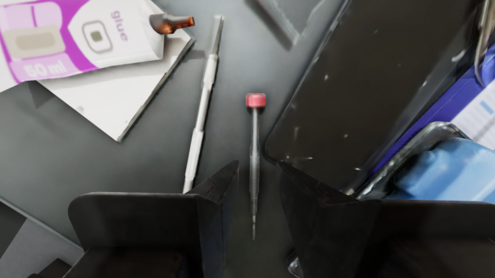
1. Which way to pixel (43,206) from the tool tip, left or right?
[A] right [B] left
B
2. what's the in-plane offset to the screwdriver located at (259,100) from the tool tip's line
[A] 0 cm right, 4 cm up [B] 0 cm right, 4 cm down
A
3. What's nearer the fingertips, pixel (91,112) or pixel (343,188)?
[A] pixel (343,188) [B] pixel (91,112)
A
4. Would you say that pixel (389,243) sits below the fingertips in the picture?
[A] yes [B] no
A
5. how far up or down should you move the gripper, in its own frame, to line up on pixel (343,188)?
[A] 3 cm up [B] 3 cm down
B
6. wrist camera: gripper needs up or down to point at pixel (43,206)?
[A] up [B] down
B
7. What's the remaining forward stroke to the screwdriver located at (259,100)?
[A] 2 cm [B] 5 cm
A
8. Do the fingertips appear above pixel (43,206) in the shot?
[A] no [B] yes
B
